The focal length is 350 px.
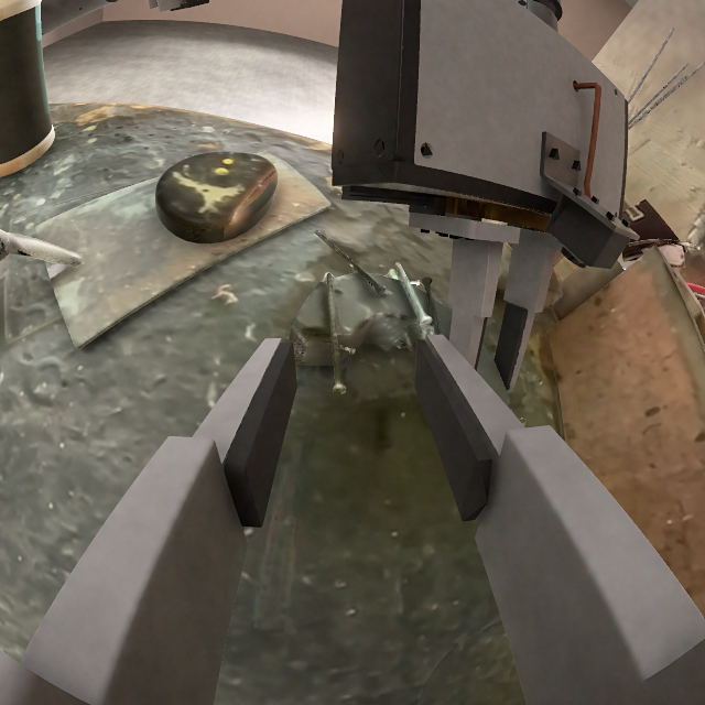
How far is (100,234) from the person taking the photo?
15.0 cm

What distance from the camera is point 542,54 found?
0.08 metres

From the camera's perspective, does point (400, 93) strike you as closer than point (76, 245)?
Yes

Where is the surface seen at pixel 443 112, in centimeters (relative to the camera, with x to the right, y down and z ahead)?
(2.5, -6.7, 7.8)

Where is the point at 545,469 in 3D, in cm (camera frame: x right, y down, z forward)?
(2.0, 1.2, 3.1)

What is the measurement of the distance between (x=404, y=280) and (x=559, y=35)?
0.14m

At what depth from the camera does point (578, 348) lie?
20.5cm

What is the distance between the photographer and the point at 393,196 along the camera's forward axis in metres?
0.11

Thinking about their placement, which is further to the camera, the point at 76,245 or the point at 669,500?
the point at 76,245

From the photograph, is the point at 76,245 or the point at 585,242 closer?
the point at 585,242

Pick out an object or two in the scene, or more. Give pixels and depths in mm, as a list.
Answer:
- screw (336,389): 119 mm
- dark rounded disc (203,183): 169 mm

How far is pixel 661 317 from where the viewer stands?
0.14 m

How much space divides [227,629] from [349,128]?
0.415 feet

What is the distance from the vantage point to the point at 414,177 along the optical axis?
8.3 centimetres

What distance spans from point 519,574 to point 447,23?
0.413ft

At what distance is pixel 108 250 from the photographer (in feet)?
0.48

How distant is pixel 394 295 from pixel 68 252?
17.0 cm

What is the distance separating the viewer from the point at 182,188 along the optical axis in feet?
0.53
